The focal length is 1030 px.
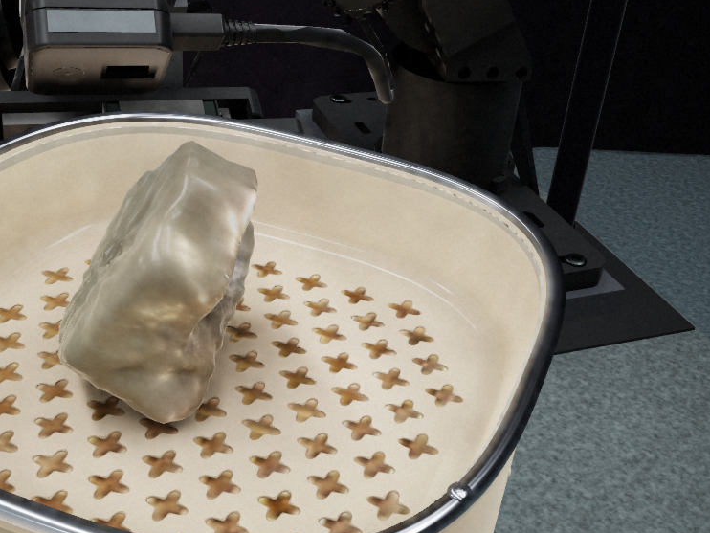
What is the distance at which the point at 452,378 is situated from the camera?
234 mm

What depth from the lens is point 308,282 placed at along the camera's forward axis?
0.263 metres

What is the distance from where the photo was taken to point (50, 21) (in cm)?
29.0

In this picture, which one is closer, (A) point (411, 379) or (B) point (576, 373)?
(A) point (411, 379)

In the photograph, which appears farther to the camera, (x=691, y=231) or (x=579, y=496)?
(x=691, y=231)

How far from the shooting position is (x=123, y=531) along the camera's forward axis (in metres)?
0.151

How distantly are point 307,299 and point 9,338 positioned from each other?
0.232 ft

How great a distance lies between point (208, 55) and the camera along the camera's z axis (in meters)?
1.750

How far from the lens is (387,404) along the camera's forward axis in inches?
8.83

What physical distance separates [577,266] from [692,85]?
1.830 m

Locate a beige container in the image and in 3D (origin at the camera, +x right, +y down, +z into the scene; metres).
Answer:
(132,130), at (-0.059, -0.036, 0.273)

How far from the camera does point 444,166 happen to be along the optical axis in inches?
18.86

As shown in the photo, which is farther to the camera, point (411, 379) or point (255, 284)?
point (255, 284)

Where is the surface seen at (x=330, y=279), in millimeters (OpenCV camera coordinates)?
(-6, 3, 265)

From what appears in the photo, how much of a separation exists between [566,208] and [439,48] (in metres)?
1.210

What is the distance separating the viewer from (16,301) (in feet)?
0.801

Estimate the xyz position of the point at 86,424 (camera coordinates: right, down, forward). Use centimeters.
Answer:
(-5.5, 3.2, 21.0)

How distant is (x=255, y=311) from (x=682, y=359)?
1.425m
